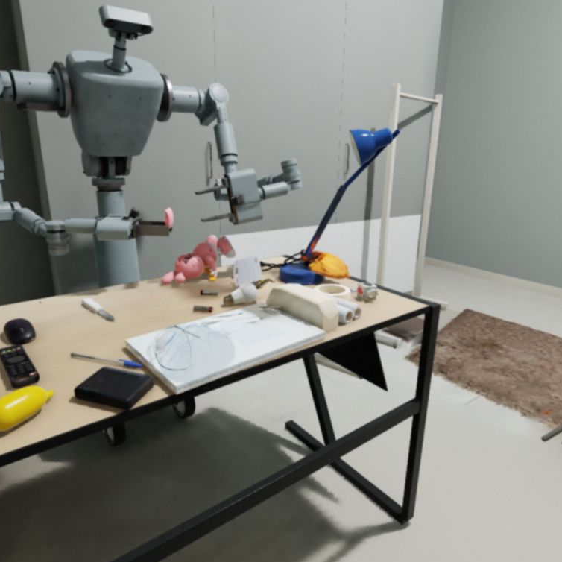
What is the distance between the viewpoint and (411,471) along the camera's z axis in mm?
1335

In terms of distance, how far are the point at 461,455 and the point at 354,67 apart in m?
2.12

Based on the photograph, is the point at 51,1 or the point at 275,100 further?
the point at 275,100

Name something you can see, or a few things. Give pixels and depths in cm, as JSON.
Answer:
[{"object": "black computer mouse", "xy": [21, 335], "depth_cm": 92.4}, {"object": "black case", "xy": [121, 397], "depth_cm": 69.7}, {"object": "cream rounded block", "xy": [317, 313], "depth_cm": 98.4}, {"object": "white rectangular slab", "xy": [291, 341], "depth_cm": 91.1}]

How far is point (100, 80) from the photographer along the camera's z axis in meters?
1.35

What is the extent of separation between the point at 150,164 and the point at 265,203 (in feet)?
2.21

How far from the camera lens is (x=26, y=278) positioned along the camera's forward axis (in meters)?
2.29

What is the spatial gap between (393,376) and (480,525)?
3.136 feet

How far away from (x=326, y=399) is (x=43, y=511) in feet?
4.01

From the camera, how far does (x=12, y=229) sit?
219.8cm

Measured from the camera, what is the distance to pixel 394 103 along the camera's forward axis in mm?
2495

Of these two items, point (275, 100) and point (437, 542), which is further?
point (275, 100)

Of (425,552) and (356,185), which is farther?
(356,185)

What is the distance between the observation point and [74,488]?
1.54 metres

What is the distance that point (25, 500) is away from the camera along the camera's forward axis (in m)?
1.49

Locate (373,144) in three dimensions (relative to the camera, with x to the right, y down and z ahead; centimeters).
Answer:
(27.2, -40.4, 128.1)

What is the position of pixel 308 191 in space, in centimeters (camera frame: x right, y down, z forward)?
(16.2, -53.4, 257.7)

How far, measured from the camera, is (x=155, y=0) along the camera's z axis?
74.13 inches
